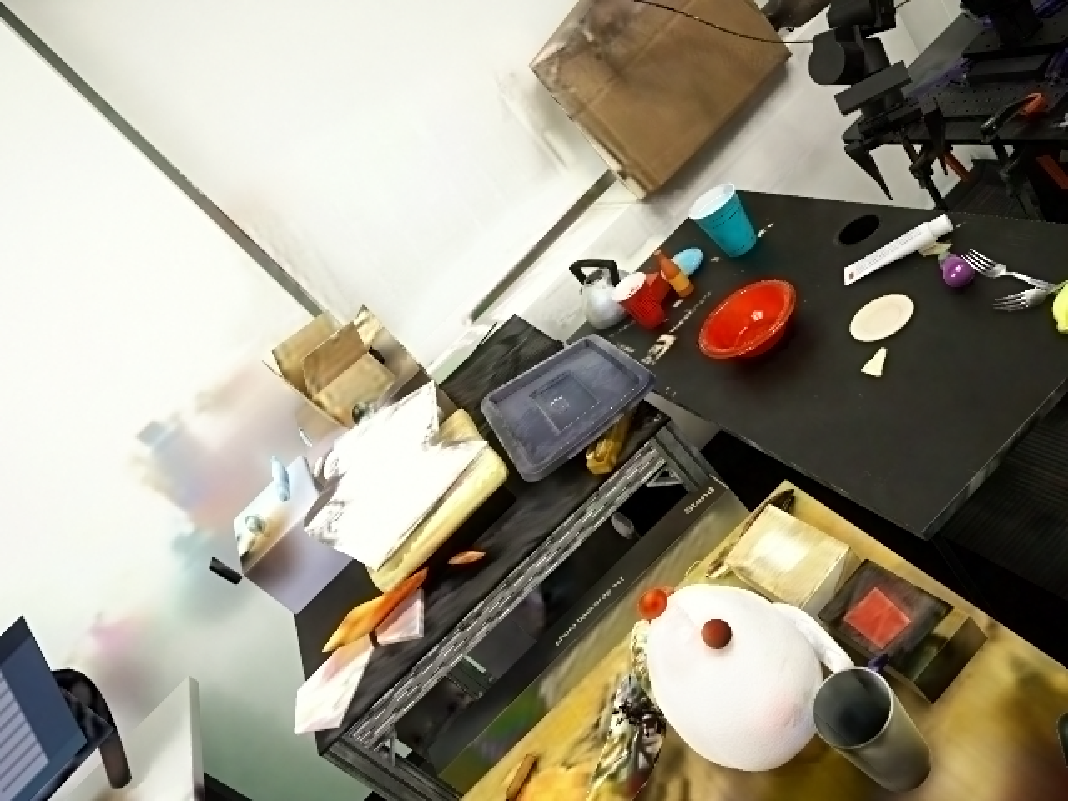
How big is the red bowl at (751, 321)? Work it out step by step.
Actual size ≈ 17.3 cm
Edge pixels: (700, 346), (795, 299)
Size in pixels = √((795 − 700)² + (346 − 299)²) = 106 px
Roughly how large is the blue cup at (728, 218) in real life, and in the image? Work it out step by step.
Actual size ≈ 14.1 cm
Edge pixels: (703, 193), (754, 244)
Size in pixels = √((754 − 703)² + (244 − 193)²) = 72 px
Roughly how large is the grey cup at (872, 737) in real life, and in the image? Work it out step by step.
Actual size ≈ 12.3 cm
Edge pixels: (831, 675), (907, 790)
Size in pixels = √((907 − 831)² + (790 − 675)²) = 138 px
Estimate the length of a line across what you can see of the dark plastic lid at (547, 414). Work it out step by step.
Actual size ≈ 26.1 cm
Edge pixels: (502, 445), (632, 358)
Size in pixels = √((632 − 502)² + (445 − 358)²) = 156 px
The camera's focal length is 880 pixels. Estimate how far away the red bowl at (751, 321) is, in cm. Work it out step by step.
Depth = focal length × actual size ÷ size in pixels = 880 × 17.3 ÷ 106 = 143.6 cm
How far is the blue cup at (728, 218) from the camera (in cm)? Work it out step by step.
Depth = focal length × actual size ÷ size in pixels = 880 × 14.1 ÷ 72 = 172.3 cm
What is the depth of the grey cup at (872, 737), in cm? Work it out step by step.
Depth = focal length × actual size ÷ size in pixels = 880 × 12.3 ÷ 138 = 78.4 cm
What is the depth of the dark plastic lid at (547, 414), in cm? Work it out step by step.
Depth = focal length × actual size ÷ size in pixels = 880 × 26.1 ÷ 156 = 147.2 cm
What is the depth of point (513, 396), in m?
1.66
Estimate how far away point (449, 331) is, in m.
2.36
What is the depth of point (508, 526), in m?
1.45
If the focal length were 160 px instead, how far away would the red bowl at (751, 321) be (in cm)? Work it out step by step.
Depth = focal length × actual size ÷ size in pixels = 160 × 17.3 ÷ 106 = 26.1 cm
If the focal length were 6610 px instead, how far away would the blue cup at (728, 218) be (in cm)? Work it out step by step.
Depth = focal length × actual size ÷ size in pixels = 6610 × 14.1 ÷ 72 = 1294.5 cm
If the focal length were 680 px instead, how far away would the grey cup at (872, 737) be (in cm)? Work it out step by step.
Depth = focal length × actual size ÷ size in pixels = 680 × 12.3 ÷ 138 = 60.6 cm
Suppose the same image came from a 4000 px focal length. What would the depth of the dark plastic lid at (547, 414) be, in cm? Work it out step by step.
Depth = focal length × actual size ÷ size in pixels = 4000 × 26.1 ÷ 156 = 669.2 cm
